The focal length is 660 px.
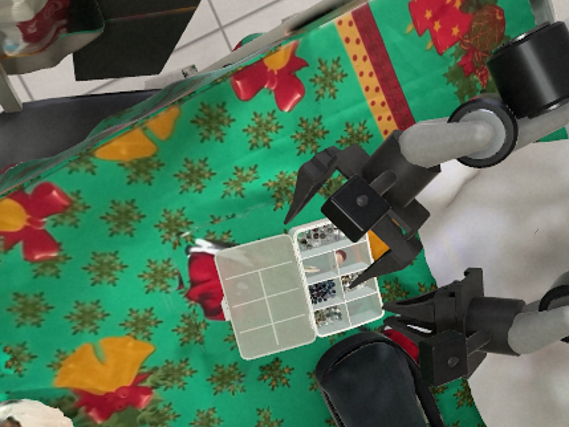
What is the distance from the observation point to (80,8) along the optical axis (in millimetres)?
683

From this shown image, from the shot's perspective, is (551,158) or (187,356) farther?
(551,158)

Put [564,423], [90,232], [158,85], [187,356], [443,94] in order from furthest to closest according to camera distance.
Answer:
[158,85], [564,423], [443,94], [187,356], [90,232]

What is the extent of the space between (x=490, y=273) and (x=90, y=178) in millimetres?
521

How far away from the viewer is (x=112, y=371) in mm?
737

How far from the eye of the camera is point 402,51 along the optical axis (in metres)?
0.796

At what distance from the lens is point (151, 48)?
89.9cm

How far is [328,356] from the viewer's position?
0.806 meters

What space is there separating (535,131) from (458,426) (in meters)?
0.506

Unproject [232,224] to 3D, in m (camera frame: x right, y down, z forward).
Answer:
(-0.060, 0.013, 0.758)

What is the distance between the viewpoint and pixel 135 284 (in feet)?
2.399

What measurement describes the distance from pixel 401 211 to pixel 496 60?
0.151 metres

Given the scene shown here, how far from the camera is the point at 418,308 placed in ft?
2.266

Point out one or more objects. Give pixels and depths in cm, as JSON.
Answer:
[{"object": "clear compartment bead box", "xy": [277, 305], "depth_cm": 77.1}]

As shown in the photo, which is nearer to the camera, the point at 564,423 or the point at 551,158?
the point at 551,158

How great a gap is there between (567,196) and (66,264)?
0.635 meters

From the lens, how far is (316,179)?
24.45 inches

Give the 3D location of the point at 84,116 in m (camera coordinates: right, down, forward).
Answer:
(-0.298, -0.145, 0.971)
